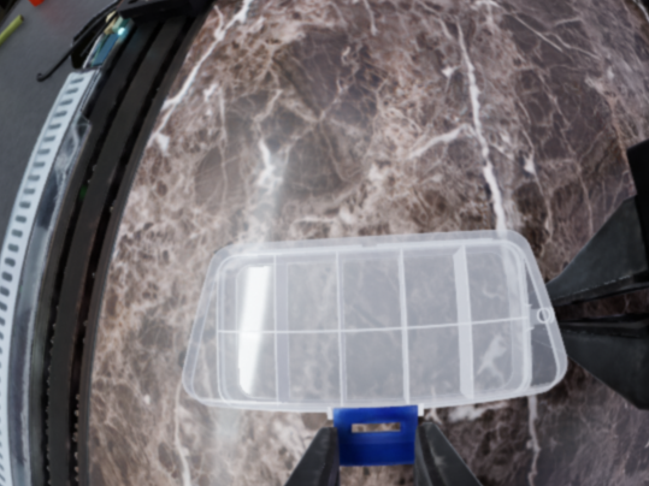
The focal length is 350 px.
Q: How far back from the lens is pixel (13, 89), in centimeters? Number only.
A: 24.3
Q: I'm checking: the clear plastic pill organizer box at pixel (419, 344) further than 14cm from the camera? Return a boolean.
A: false
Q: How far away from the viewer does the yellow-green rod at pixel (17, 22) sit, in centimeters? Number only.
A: 28.6
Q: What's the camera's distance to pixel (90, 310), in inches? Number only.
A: 6.6
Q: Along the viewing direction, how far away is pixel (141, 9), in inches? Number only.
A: 7.8
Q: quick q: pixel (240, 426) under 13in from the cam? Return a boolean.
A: true
